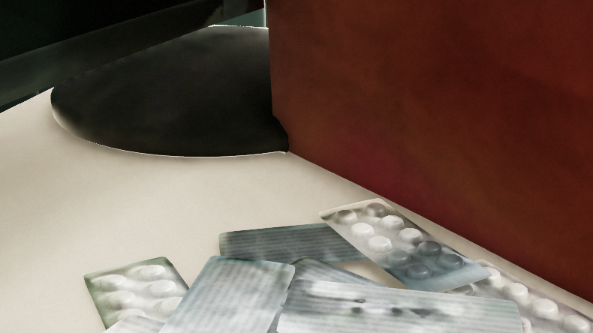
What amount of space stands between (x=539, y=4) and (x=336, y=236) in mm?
125

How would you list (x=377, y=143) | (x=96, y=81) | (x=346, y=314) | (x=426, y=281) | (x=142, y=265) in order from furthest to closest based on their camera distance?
(x=96, y=81) → (x=377, y=143) → (x=142, y=265) → (x=426, y=281) → (x=346, y=314)

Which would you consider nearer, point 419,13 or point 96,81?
point 419,13

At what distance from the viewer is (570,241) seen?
0.259m

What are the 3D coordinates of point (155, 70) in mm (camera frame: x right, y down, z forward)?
(-87, -59, 434)

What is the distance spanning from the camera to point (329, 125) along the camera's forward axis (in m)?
0.360

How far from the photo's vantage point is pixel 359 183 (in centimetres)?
35.5

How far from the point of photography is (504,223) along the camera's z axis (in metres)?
0.283

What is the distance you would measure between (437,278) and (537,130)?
0.068 m

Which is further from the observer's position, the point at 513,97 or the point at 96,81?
the point at 96,81

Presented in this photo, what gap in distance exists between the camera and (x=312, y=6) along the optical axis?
34.5 centimetres

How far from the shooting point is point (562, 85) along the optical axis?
0.250 meters

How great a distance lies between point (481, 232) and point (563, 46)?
88mm

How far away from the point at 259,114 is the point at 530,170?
17.6 cm

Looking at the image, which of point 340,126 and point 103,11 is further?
point 340,126

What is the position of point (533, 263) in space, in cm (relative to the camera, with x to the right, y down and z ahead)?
(9.5, 3.9, 27.6)

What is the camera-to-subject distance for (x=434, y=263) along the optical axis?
10.82 inches

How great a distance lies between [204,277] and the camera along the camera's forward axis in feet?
0.838

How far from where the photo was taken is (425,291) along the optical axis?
0.255m

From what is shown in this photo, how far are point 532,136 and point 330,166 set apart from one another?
129 millimetres

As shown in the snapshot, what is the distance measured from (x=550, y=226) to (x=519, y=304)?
1.29 inches

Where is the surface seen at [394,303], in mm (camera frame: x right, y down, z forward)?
(34, 47, 239)

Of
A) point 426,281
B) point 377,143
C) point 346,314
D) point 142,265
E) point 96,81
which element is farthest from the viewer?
point 96,81
